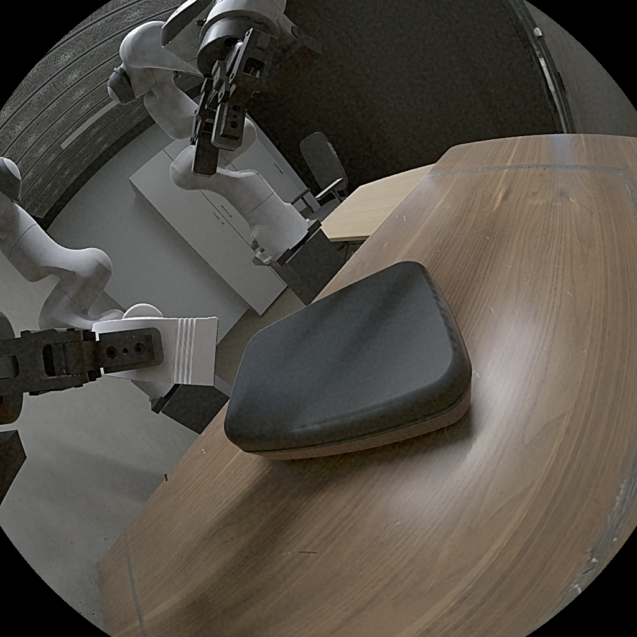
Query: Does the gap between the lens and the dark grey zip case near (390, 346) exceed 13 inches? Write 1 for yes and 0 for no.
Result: 0
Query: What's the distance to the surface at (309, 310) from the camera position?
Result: 11.1 inches
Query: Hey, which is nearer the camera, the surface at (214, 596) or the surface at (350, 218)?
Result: the surface at (214, 596)
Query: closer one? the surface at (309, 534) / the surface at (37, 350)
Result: the surface at (37, 350)
